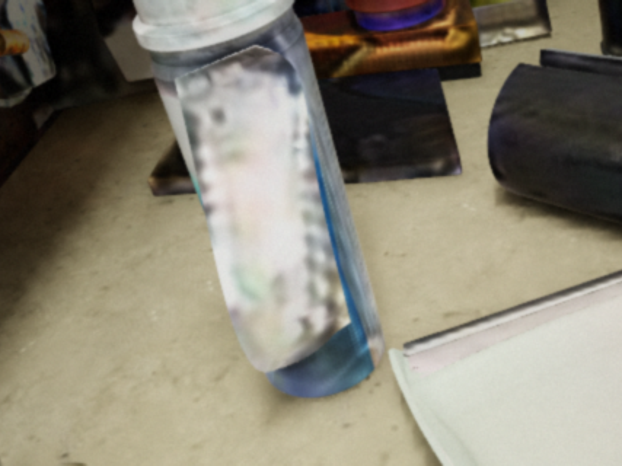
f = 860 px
<question>The dark cylinder at [580, 140]: less than 8 in from camera? Answer yes or no.</question>
<answer>no</answer>
<question>depth from camera for the spray can at [305, 264]
Answer in inches.</question>
<answer>Roughly 15.1 in from the viewpoint.</answer>
<question>Checking: how far is the dark cylinder at [580, 140] from the surface at [153, 294] in inches?</question>
<answer>They're about 11.1 in apart.</answer>
<question>i need the depth for the surface at [305, 342]
Answer in inches.</question>
<answer>Depth: 16.2 in.</answer>
<question>Report the depth value at the surface at [236, 176]. Answer in inches.</question>
<answer>Approximately 14.2 in.</answer>
<question>If you measured from the camera, would the surface at [402, 431] or the surface at [284, 21] be closer?</question>
<answer>Looks like the surface at [284, 21].</answer>
<question>Taking depth into account, what's the distance between the surface at [402, 431] and the surface at [305, 342] in inches?</question>
<answer>Looks like 2.5 in.</answer>
